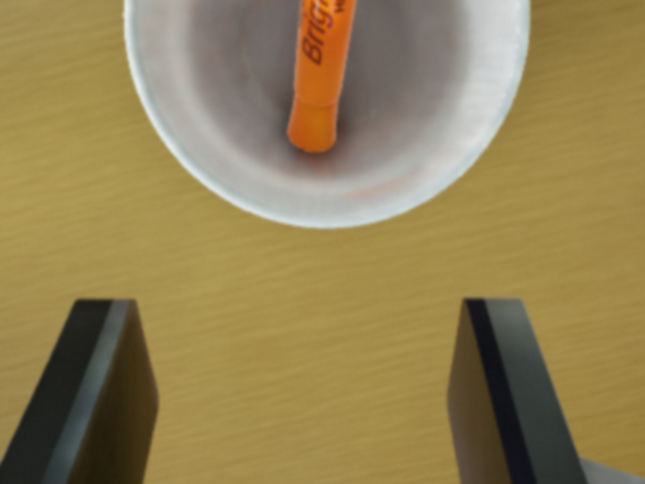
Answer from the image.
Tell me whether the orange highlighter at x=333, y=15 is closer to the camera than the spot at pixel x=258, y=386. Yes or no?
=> yes
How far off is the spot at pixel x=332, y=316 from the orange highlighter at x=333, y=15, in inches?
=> around 5.6 inches
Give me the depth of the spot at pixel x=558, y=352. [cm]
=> around 31.5 centimetres
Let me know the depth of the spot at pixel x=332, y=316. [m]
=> around 0.308 metres
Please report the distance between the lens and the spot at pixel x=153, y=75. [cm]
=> around 20.1 centimetres
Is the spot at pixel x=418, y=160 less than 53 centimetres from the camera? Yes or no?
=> yes
